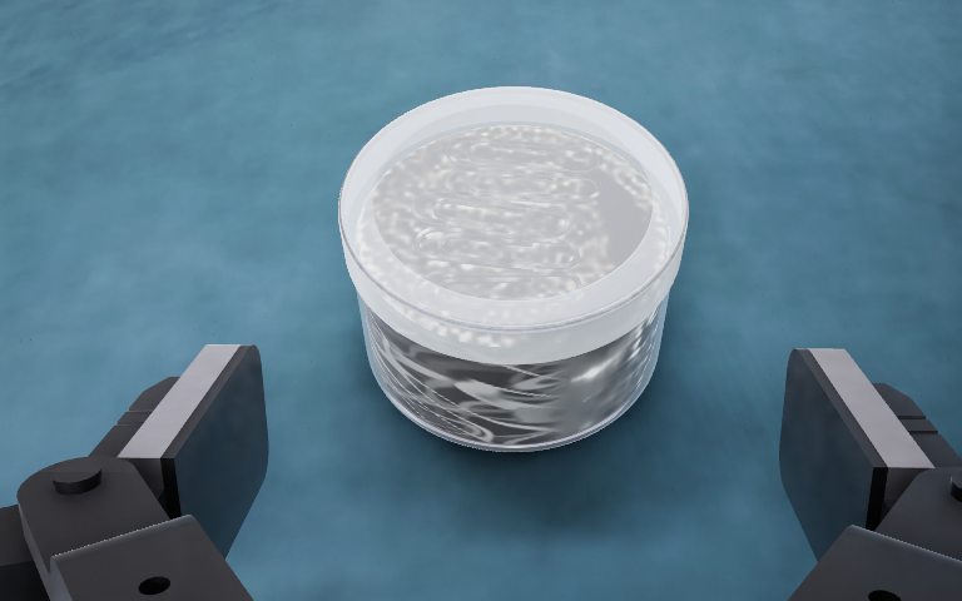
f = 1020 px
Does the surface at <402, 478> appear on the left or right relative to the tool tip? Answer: To grasp the surface at <402, 478>, the jaws have to slide left.
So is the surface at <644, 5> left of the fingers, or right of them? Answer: Measured against the claw, the surface at <644, 5> lies right.
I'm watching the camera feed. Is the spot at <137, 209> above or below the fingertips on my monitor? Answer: The spot at <137, 209> appears above the fingertips in the picture.
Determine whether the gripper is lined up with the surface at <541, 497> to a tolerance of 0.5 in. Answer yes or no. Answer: No.
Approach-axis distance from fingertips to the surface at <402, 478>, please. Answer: The approach-axis offset between the TCP and the surface at <402, 478> is 0.02 m.
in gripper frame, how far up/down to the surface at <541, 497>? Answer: The gripper's vertical error to the surface at <541, 497>, expressed in its own frame, is 0.03 m down.
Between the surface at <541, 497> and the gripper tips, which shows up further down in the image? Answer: In the image, the surface at <541, 497> appears further down.
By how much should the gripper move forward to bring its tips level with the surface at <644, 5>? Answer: The forward offset of the surface at <644, 5> from the gripper's fingertips along the approach axis is 0.15 m.
